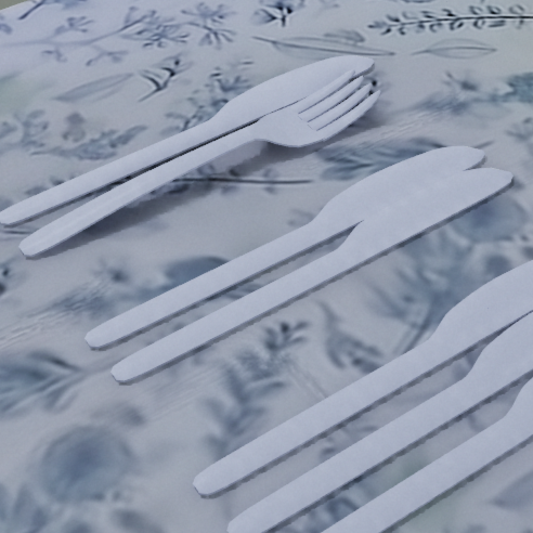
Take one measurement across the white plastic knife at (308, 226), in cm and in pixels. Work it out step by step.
Real size: about 16.8 cm
Edge pixels: (84, 338), (470, 147)
Size in pixels = sqrt((470 - 84)^2 + (338 - 147)^2) = 431 px
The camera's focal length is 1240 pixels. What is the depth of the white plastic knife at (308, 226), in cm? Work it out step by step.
Depth = focal length * real size / size in pixels = 1240 * 16.8 / 431 = 48.3 cm
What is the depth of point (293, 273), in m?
0.444
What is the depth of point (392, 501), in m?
0.374
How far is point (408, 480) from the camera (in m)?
0.380
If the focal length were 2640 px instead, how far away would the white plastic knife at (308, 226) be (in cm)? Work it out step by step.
Depth = focal length * real size / size in pixels = 2640 * 16.8 / 431 = 102.9 cm
